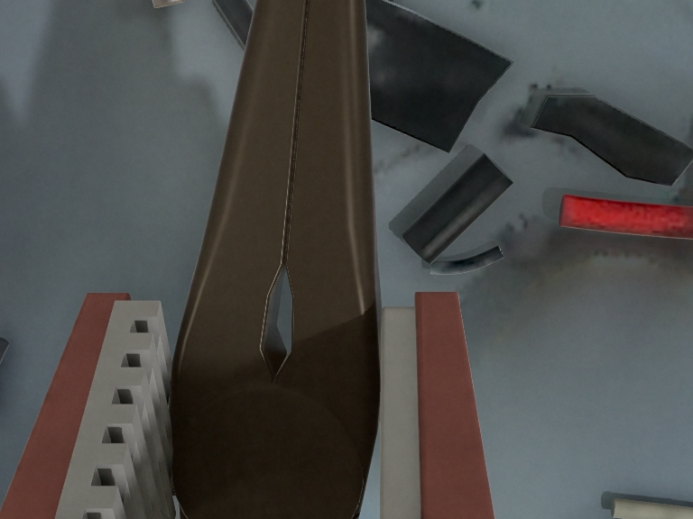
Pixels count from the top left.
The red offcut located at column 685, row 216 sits 145 mm from the camera.
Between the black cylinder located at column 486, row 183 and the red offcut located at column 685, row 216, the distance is 27 mm.
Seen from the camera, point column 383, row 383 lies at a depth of 89 mm.
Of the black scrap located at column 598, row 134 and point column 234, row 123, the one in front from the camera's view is point column 234, row 123.
